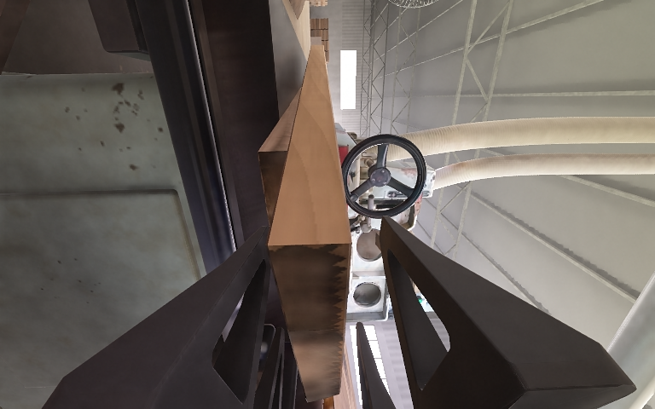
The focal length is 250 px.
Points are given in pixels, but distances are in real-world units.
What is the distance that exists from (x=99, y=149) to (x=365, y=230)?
28.07 inches

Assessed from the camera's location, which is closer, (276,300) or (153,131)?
(276,300)

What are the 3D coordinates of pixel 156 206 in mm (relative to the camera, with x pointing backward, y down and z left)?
(-397, 3, 274)

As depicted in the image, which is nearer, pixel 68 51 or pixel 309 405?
pixel 309 405

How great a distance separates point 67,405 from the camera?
0.04 metres

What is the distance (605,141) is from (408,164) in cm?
109.2

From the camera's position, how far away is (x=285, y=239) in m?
0.06

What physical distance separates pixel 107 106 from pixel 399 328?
46.5 cm

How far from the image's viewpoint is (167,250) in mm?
431

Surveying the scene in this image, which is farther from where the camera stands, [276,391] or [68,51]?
[68,51]

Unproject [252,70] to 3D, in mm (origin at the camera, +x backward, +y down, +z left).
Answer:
(-205, -111, 62)

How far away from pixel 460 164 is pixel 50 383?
5.240 feet

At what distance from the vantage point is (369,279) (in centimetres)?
104.3

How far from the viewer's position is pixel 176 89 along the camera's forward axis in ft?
0.53

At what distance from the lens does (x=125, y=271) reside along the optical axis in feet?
1.46

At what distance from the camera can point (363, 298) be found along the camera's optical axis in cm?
117.2

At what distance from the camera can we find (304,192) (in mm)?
79
